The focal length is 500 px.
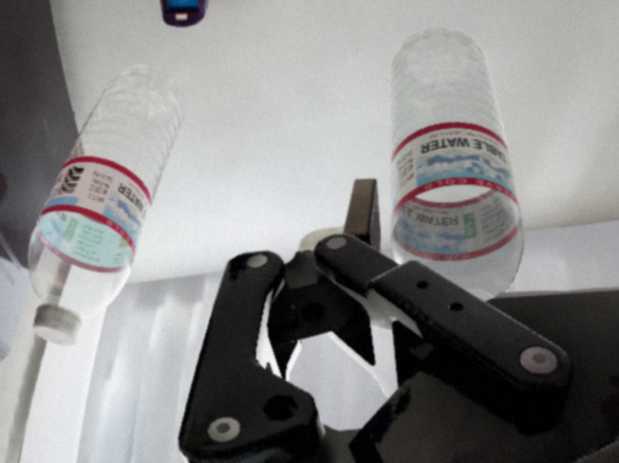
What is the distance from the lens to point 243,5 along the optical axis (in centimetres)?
29.0

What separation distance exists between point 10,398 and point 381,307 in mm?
390

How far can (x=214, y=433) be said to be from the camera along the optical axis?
0.234 feet

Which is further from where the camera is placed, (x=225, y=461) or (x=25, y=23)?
(x=25, y=23)

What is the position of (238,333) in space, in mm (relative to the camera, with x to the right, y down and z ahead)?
(-14, 19, 92)

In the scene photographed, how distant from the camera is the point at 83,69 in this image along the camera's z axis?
1.110 feet

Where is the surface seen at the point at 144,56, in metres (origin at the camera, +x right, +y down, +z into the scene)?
(-0.121, -0.124, 0.327)

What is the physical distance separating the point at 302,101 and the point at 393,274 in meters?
0.277

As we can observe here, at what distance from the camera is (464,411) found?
0.070m

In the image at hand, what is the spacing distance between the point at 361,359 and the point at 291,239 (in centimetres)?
38.6

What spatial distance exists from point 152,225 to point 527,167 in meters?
0.365

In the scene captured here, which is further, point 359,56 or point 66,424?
point 66,424

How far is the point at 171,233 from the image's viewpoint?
1.669ft

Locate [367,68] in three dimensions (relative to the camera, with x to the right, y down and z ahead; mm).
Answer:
(36, -111, 321)

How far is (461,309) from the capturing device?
8.2cm

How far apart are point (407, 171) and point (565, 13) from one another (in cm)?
16.0

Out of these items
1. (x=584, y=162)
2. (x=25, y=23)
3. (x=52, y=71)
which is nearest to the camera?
(x=25, y=23)

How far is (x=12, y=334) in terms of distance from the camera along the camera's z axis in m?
0.285

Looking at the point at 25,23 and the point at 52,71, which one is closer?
the point at 25,23

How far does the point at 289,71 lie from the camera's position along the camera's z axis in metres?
0.330

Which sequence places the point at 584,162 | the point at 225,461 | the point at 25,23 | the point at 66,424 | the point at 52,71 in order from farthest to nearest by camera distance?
the point at 66,424, the point at 584,162, the point at 52,71, the point at 25,23, the point at 225,461

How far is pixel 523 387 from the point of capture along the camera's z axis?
6.5 cm

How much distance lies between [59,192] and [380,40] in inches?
8.47
